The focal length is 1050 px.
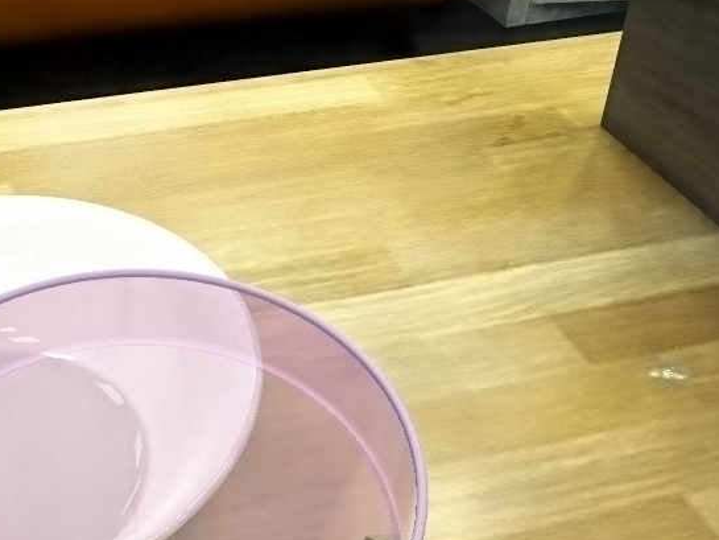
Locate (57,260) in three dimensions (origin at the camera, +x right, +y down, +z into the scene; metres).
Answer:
(-0.100, -0.003, 0.338)

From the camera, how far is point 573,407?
35.9cm

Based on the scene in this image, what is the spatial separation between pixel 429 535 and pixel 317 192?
0.572 feet

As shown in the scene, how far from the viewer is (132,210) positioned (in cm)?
42.1

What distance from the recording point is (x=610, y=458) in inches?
13.51

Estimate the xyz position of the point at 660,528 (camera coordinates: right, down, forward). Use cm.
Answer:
(8.3, 7.2, 32.4)

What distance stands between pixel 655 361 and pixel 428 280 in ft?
0.265

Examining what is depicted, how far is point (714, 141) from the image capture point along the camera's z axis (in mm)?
442

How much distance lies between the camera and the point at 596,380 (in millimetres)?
370

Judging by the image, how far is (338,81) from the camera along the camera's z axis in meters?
0.524

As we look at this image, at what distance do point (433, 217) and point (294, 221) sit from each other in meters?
0.057

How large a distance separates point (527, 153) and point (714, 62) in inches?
3.39

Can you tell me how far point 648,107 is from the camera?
47.4 cm

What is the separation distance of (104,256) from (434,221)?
151mm

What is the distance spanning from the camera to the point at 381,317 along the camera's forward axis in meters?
0.384

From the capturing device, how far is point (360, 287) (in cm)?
39.6

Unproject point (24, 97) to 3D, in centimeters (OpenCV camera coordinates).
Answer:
(-63.7, -32.8, 190.8)
